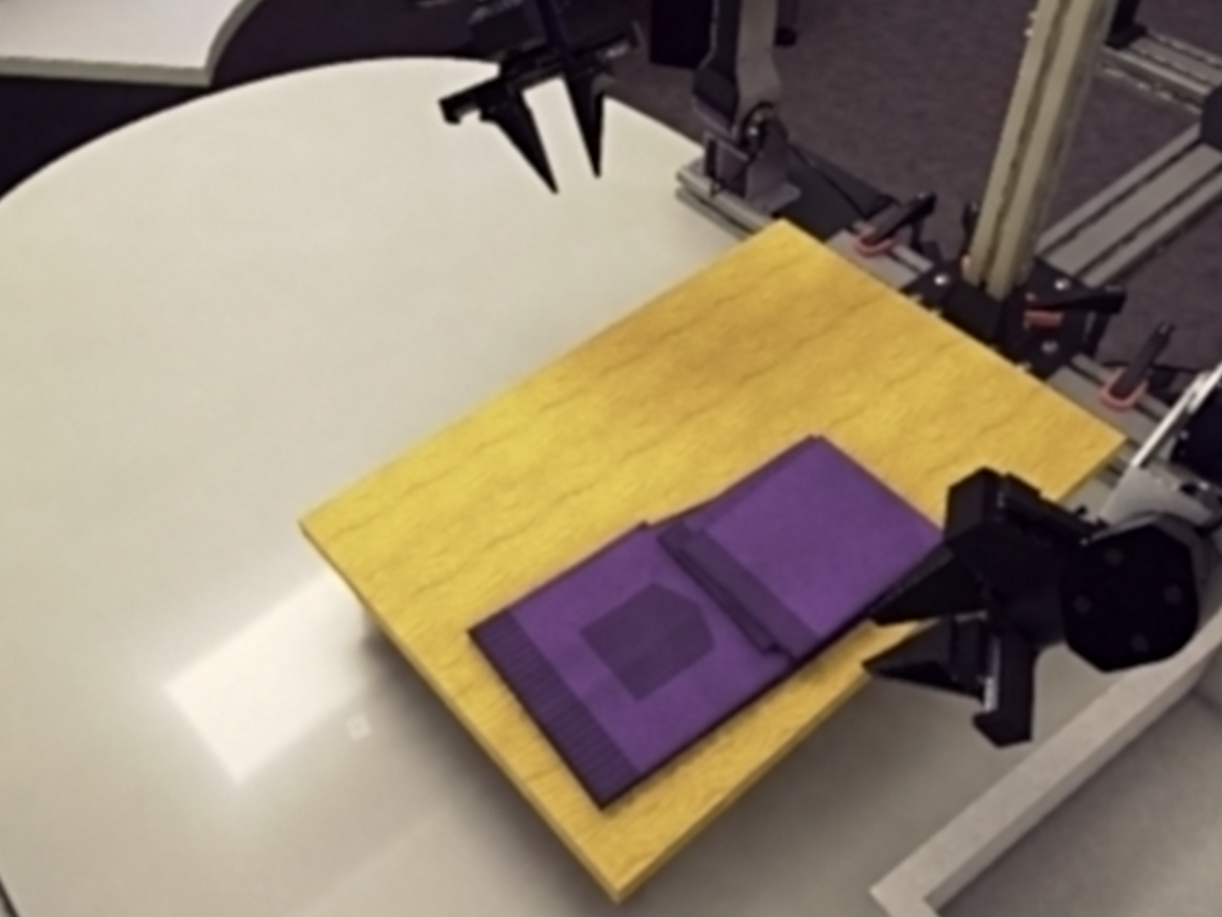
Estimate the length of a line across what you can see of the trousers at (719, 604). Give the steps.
Actual size ≈ 14.7 cm
Edges: (661, 520), (777, 686)
Size in pixels = √((777 - 661)² + (686 - 520)²) = 203 px
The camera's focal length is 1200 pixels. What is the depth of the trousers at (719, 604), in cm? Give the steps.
Distance from the camera = focal length × actual size / size in pixels = 1200 × 14.7 / 203 = 86.9 cm
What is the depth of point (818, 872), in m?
0.806
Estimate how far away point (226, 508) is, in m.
1.036
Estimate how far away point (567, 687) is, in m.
0.783
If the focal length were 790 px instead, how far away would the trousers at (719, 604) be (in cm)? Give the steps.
Distance from the camera = focal length × actual size / size in pixels = 790 × 14.7 / 203 = 57.2 cm
